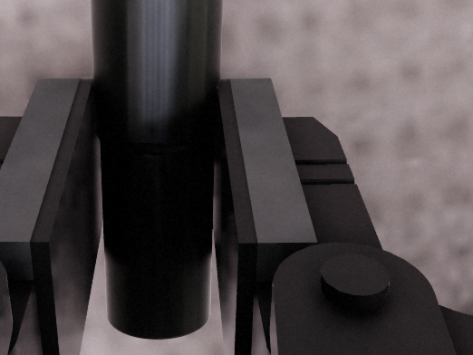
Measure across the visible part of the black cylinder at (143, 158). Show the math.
True size ≈ 1.4 cm
Edges: (100, 158), (214, 158)
Apparent size = 214 - 100 = 114 px
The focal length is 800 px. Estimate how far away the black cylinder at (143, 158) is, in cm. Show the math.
Distance from the camera = focal length * true size / apparent size = 800 * 1.4 / 114 = 9.8 cm
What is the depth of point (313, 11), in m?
0.14
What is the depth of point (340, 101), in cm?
13.8
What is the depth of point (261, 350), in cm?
6.5
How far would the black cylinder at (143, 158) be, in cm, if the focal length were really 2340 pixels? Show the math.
Distance from the camera = focal length * true size / apparent size = 2340 * 1.4 / 114 = 28.7 cm
